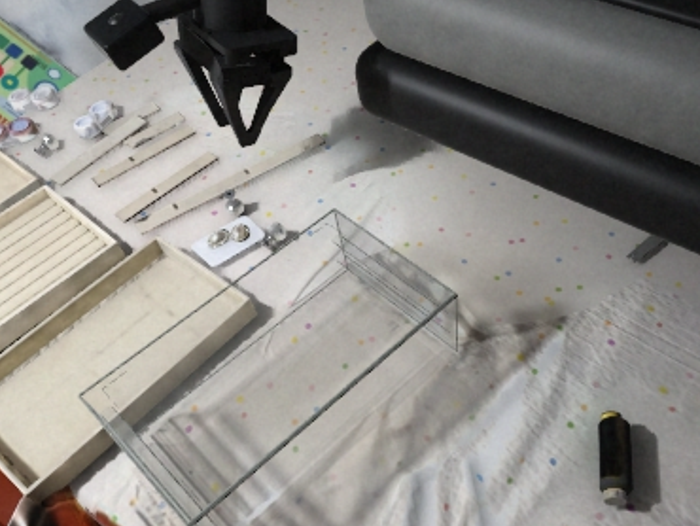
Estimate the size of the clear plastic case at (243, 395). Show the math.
Real size: about 23.9 cm
Edge pixels: (149, 481), (400, 253)
Apparent size = sqrt((400 - 149)^2 + (481 - 253)^2) = 339 px
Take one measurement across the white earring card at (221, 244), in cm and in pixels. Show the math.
Real size: about 6.1 cm
Edge pixels: (200, 257), (256, 225)
Apparent size = sqrt((256 - 200)^2 + (257 - 225)^2) = 64 px
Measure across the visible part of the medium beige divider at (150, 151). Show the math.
Real size: about 12.0 cm
Edge pixels: (94, 183), (192, 128)
Apparent size = sqrt((192 - 94)^2 + (183 - 128)^2) = 112 px
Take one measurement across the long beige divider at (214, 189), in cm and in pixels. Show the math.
Real size: about 21.1 cm
Edge pixels: (138, 228), (321, 137)
Apparent size = sqrt((321 - 138)^2 + (228 - 137)^2) = 204 px
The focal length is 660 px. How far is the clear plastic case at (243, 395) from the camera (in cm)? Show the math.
Depth = focal length * real size / apparent size = 660 * 23.9 / 339 = 46.5 cm
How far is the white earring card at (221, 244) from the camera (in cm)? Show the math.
Depth = focal length * real size / apparent size = 660 * 6.1 / 64 = 62.9 cm
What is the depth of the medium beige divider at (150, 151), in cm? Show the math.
Depth = focal length * real size / apparent size = 660 * 12.0 / 112 = 70.7 cm
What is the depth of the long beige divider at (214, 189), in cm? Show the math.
Depth = focal length * real size / apparent size = 660 * 21.1 / 204 = 68.3 cm
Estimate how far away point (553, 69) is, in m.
0.482
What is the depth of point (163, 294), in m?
0.598
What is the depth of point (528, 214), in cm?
62.6
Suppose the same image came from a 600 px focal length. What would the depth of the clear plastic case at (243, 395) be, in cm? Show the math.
Depth = focal length * real size / apparent size = 600 * 23.9 / 339 = 42.3 cm
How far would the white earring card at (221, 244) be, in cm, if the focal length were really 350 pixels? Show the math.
Depth = focal length * real size / apparent size = 350 * 6.1 / 64 = 33.4 cm
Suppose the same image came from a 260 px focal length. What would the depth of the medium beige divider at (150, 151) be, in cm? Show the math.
Depth = focal length * real size / apparent size = 260 * 12.0 / 112 = 27.9 cm
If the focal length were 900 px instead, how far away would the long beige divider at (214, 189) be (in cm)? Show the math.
Depth = focal length * real size / apparent size = 900 * 21.1 / 204 = 93.1 cm
